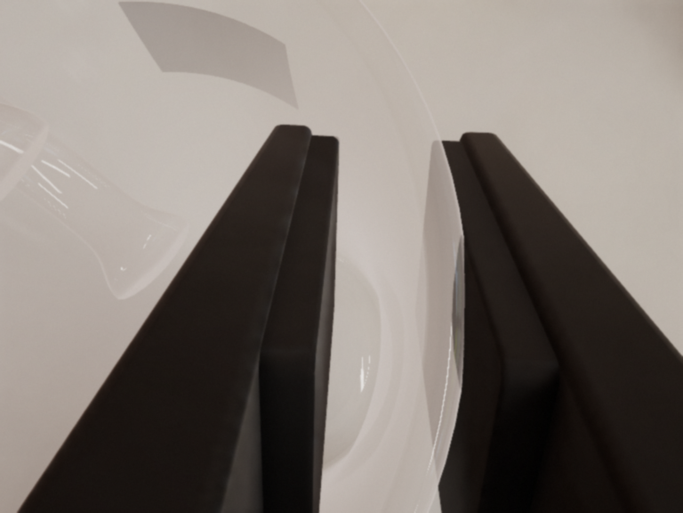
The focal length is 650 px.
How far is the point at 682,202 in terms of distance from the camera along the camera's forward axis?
17.6 centimetres

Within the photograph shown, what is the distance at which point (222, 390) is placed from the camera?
31mm

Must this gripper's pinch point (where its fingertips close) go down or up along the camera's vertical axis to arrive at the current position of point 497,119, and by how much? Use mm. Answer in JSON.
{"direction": "up", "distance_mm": 37}

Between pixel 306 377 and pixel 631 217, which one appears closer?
pixel 306 377

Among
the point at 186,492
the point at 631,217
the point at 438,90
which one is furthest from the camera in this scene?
the point at 438,90

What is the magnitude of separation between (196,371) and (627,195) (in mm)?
172

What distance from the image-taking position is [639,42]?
188 millimetres

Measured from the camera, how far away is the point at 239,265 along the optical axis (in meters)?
0.04

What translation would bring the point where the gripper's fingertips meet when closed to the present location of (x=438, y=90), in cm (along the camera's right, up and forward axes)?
(2.5, 4.8, 12.3)

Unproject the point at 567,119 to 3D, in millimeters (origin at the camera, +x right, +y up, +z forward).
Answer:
(65, 39, 187)

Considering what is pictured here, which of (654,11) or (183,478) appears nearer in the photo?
(183,478)

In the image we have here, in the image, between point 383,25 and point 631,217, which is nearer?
point 631,217

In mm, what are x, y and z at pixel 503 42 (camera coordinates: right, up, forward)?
(49, 65, 197)

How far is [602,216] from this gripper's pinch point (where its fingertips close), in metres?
0.12

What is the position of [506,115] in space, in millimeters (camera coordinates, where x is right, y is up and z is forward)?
(49, 42, 192)

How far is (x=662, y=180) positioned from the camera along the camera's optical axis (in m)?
0.18

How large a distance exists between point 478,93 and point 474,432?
6.64 inches

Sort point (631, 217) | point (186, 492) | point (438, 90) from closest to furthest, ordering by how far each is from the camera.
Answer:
point (186, 492), point (631, 217), point (438, 90)

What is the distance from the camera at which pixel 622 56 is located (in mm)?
188

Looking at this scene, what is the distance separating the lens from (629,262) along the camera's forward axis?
17.5 cm

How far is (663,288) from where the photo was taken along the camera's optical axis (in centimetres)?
17.2

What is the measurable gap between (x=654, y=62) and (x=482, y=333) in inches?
6.97

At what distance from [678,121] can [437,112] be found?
6.7 centimetres

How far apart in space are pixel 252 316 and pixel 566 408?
1.7cm

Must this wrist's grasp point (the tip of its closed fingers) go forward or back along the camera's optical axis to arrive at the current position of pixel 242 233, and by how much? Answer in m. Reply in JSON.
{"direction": "back", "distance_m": 0.030}

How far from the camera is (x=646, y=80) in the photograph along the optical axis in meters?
0.18

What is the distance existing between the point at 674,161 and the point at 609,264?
0.111 feet
